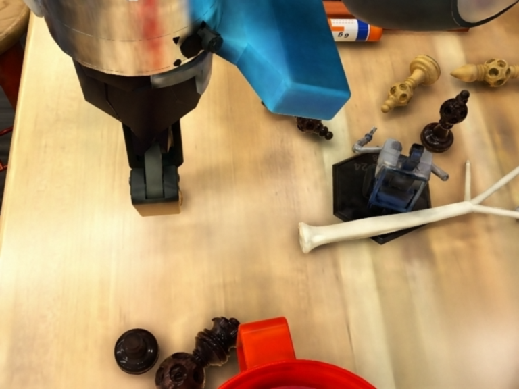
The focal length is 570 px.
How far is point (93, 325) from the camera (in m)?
0.408
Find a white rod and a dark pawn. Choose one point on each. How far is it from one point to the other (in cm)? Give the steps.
White rod: pixel (364, 228), depth ~ 44.0 cm
Dark pawn: pixel (138, 348), depth ~ 37.4 cm
Offset across the image ~ 17.6 cm
Depth offset = 44.0 - 37.4 = 6.6 cm
Distance = sqrt(offset across the image**2 + depth offset**2) = sqrt(17.6**2 + 6.6**2) = 18.8 cm
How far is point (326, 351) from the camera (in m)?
0.415
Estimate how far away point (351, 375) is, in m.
0.327
